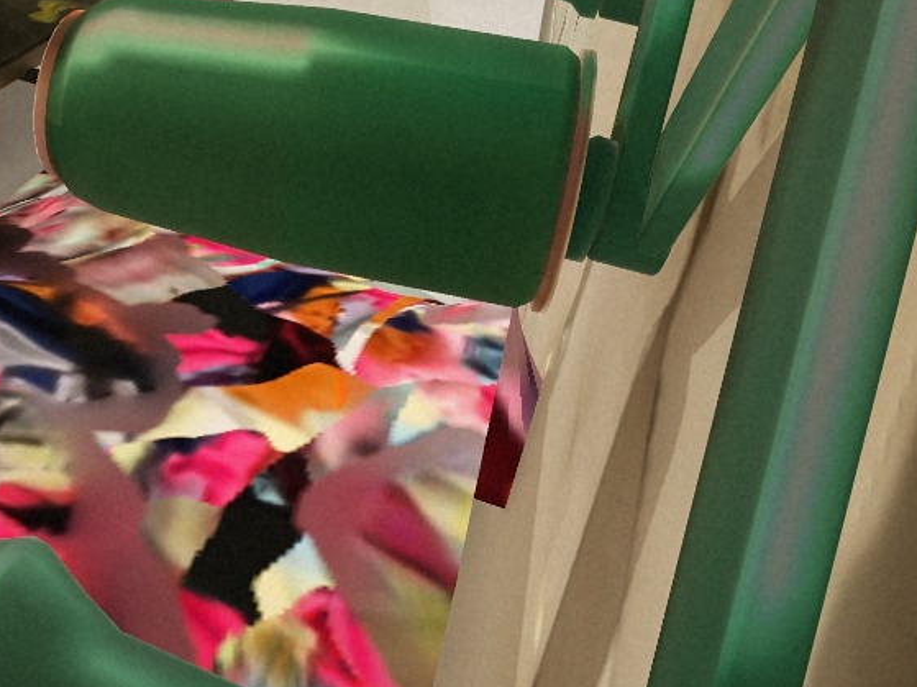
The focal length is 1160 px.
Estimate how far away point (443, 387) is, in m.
0.381
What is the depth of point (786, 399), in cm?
10.1
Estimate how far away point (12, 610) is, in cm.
11.8
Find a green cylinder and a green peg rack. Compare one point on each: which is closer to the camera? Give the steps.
Green cylinder: pixel (220, 136), depth ≈ 23.2 cm
Green peg rack: pixel (855, 105), depth ≈ 10.2 cm
Depths: 10.2 < 23.2
Answer: green peg rack
